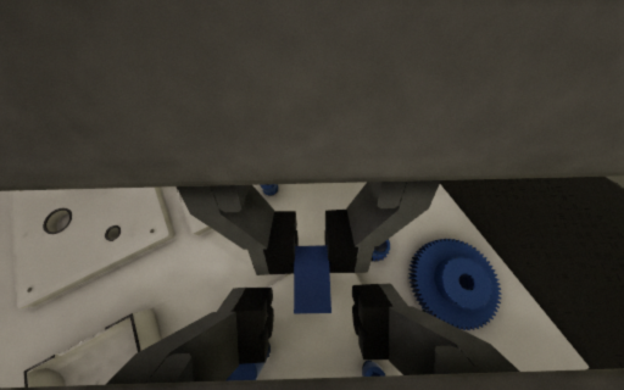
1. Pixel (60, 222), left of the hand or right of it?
Left
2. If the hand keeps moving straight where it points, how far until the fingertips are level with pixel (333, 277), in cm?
6.5 cm
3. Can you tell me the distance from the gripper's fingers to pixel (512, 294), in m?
0.173 m
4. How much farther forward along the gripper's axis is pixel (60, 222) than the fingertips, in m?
0.097 m
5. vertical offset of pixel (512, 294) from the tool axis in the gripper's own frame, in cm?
3.9 cm down
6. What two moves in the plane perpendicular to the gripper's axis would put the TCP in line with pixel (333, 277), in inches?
0.6 in right; 0.9 in down
